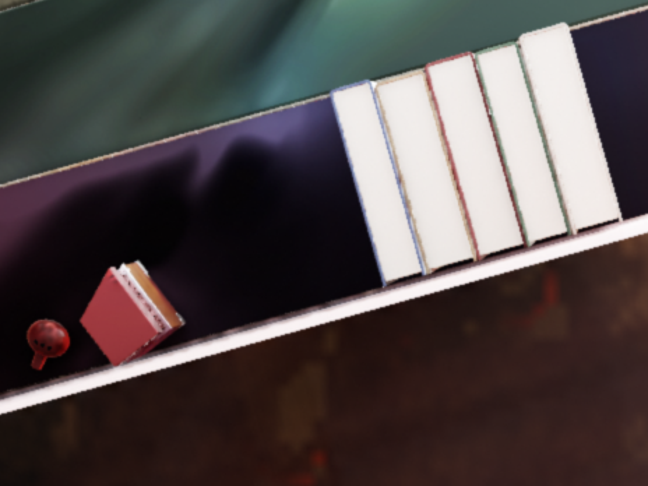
Tell me how far into the scene the red ocarina located at [42, 341] sits, measured from the camera. Answer in m. Roughly is fine.
2.6 m.
depth of the red box located at [119, 310]
Answer in m. Roughly is fine.
2.4 m.
Compute the depth of the spot at [232, 302] in camera coordinates. Answer in m. Roughly is fine.
2.6 m.
how far is it the book located at [584, 172] to the spot at [481, 422]
Answer in m. Roughly is fine.
1.7 m.
Let me know the depth of the book located at [584, 172]. Answer in m. Roughly is fine.
2.2 m.
Need the farther of the spot at [453, 60] and the spot at [481, 422] from the camera.
The spot at [481, 422].
How far is the spot at [638, 351] from where the picture was taken in m? Roughly is fine.
3.8 m.
